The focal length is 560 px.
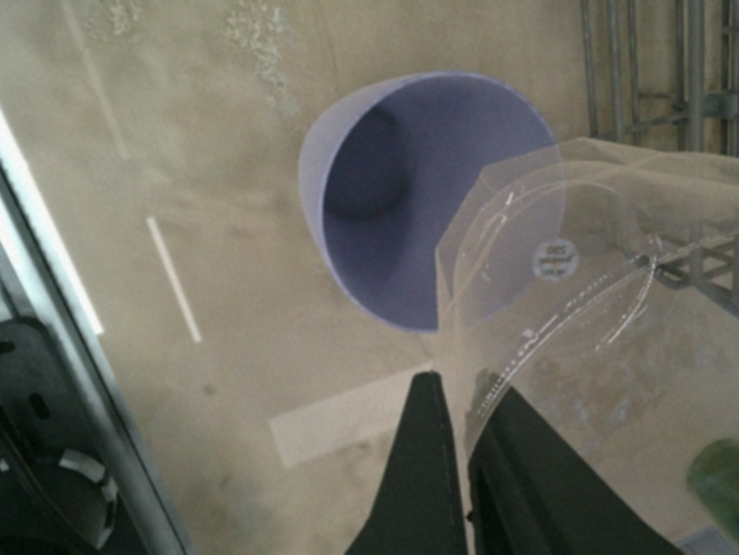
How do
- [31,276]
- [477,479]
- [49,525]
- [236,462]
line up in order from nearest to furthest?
[477,479], [49,525], [31,276], [236,462]

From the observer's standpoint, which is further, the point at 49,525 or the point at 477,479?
the point at 49,525

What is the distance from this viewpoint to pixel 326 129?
18.8 cm

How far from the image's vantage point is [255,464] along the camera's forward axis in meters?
0.337

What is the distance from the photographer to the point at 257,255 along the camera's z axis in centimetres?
29.8

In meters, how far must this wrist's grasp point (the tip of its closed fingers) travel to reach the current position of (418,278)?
0.154

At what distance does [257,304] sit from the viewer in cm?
30.6

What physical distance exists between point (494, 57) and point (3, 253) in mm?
266

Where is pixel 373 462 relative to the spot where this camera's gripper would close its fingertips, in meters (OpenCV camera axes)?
(-0.010, 0.100, 0.273)

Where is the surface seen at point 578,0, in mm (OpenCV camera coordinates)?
(114, -150, 298)

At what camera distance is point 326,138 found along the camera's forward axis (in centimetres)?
18.0

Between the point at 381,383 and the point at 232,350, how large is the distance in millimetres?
92

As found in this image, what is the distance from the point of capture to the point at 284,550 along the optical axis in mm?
362

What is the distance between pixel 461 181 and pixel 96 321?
0.640 ft

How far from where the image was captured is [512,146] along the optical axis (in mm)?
209

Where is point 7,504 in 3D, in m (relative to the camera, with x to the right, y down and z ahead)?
(-0.163, 0.102, 0.258)

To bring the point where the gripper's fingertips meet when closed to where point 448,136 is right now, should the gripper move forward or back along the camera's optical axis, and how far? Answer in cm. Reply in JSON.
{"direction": "forward", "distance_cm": 17.1}

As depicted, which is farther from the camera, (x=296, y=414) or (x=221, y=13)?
(x=296, y=414)

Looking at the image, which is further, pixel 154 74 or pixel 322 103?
pixel 322 103

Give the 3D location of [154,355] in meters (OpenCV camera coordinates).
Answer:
(-0.114, 0.042, 0.301)

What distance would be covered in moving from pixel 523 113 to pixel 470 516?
0.142 metres

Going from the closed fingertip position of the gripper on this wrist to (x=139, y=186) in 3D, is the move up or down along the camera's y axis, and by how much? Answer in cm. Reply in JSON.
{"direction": "up", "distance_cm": 6.3}

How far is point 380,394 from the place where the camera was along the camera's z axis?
344 millimetres

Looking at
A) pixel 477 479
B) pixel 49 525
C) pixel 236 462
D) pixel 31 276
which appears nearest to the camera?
pixel 477 479

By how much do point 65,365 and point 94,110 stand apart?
13.0 centimetres

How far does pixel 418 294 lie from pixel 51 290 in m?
0.187

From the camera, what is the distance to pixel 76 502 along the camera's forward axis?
10.82 inches
